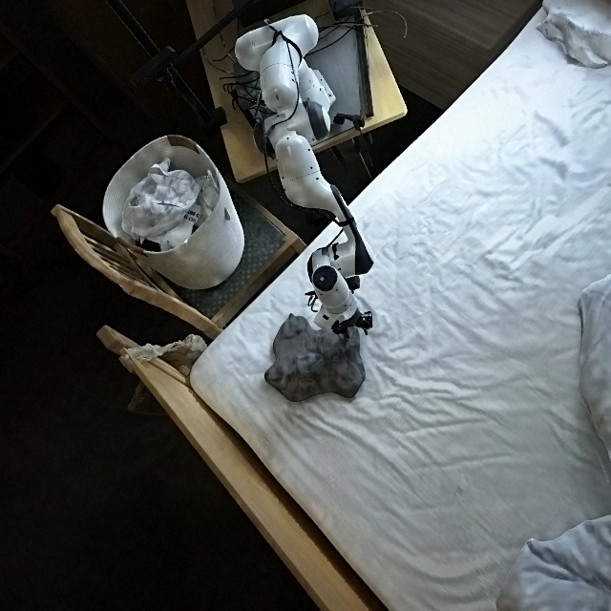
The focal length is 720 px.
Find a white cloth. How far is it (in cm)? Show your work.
Position in the image: (158, 207)
Edges: (128, 237), (186, 172)
Span in the image = √((186 - 128)² + (237 - 172)²) = 87 px
Real span ≈ 27.9 cm
Depth = focal length × real span / span in the image = 720 × 27.9 / 87 = 230.9 cm
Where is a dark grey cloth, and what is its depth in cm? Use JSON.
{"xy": [340, 368], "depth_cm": 215.4}
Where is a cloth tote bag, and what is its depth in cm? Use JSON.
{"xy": [180, 357], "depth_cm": 236.9}
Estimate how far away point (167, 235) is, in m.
2.26
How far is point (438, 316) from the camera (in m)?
2.17
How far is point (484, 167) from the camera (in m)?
2.30
